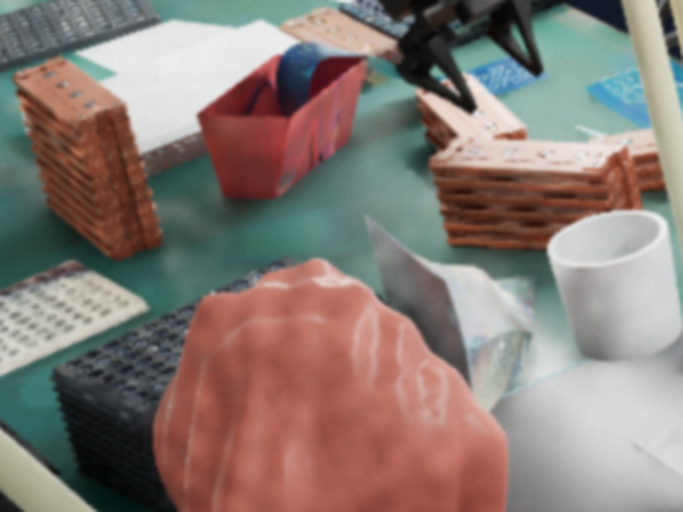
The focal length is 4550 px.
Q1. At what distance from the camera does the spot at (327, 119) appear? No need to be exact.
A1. around 15 feet

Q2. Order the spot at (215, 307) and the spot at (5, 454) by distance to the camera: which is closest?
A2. the spot at (5, 454)

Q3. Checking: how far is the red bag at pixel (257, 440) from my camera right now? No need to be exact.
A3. around 12 feet

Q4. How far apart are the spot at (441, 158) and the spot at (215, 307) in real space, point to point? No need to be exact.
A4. around 2 feet

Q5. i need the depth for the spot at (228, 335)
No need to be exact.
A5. around 12 feet

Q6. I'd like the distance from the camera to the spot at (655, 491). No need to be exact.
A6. around 12 feet

